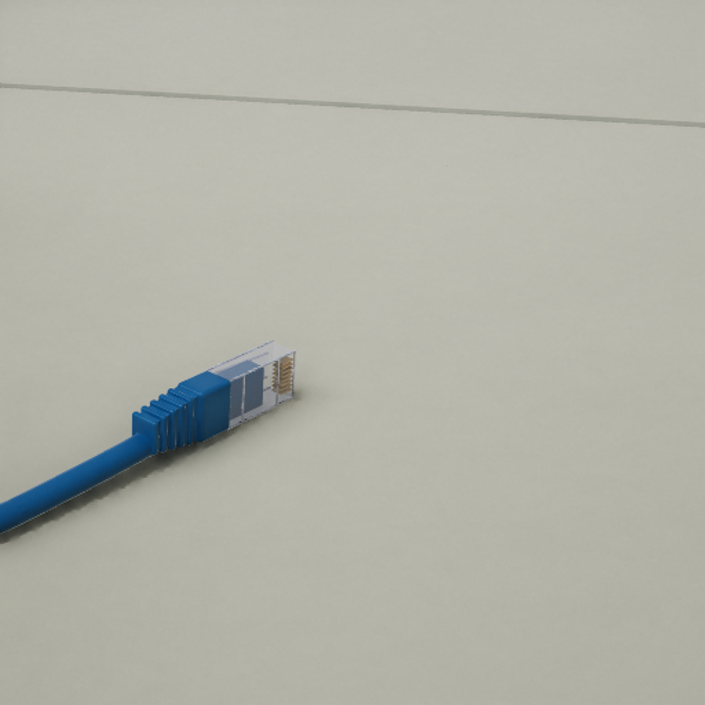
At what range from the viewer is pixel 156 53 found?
0.685 metres

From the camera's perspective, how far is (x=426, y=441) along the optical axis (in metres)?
0.486

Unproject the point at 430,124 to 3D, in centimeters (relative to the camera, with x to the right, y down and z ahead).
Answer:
(2.2, -6.4, 64.2)

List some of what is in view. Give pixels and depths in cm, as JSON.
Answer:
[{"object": "ethernet cable plug", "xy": [234, 404], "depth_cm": 48.5}, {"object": "blue ethernet cable", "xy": [110, 467], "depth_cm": 46.2}]

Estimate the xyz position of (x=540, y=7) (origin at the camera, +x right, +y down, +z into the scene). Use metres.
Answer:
(0.060, -0.111, 0.732)

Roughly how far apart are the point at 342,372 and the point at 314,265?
0.055m

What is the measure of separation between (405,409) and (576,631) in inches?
3.45

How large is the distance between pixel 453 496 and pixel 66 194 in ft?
0.565

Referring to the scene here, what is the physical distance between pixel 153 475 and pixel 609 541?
0.094 m

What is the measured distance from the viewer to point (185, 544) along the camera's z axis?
1.470 ft

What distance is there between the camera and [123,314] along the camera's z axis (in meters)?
0.534

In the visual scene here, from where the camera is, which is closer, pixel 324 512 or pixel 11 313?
pixel 324 512

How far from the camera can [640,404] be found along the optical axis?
1.653 feet

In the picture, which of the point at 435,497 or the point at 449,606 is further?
the point at 435,497

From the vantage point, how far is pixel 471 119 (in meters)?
0.647

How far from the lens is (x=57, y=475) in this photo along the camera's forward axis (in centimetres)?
45.7

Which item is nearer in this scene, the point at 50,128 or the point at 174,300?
the point at 174,300

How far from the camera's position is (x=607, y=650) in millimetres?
421
